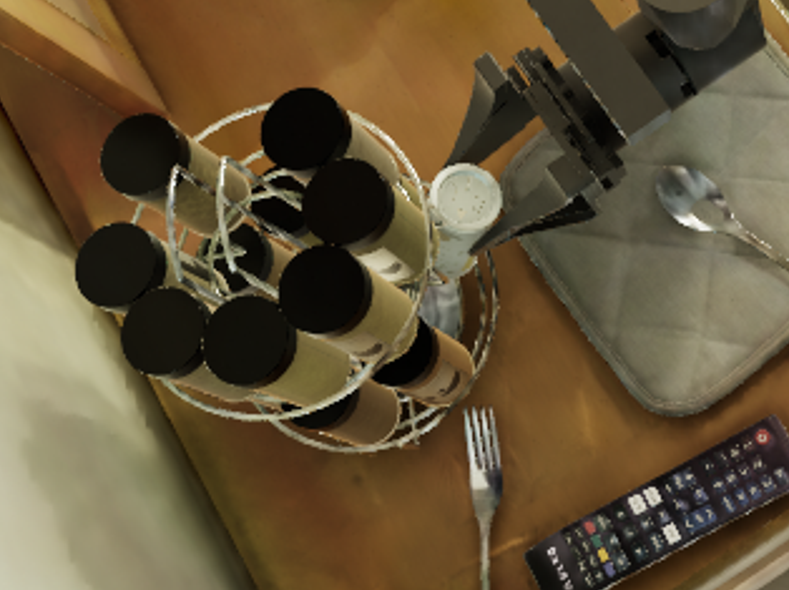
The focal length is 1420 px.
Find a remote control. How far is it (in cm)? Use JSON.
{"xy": [684, 495], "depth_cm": 83.3}
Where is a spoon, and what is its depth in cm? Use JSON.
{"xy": [684, 194], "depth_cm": 90.3}
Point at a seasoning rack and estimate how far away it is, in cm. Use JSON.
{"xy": [428, 295], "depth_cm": 91.2}
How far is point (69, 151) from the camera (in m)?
1.01
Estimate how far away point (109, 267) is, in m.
0.71
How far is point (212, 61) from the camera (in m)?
1.02
